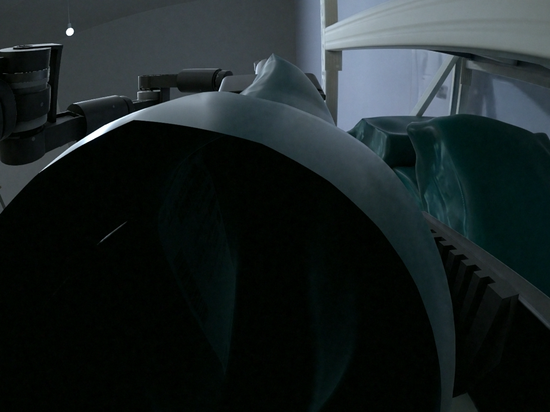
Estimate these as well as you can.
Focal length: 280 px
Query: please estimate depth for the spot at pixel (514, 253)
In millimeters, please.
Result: 187 mm.
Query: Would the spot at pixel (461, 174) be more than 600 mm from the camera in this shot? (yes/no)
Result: no
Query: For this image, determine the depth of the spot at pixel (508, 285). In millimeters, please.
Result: Close to 30 mm.
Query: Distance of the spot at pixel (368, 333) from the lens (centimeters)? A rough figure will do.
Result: Around 7 cm.
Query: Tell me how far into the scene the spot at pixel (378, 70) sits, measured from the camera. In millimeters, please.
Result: 1186 mm, roughly.
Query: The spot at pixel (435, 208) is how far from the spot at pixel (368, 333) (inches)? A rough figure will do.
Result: It's about 11 in.
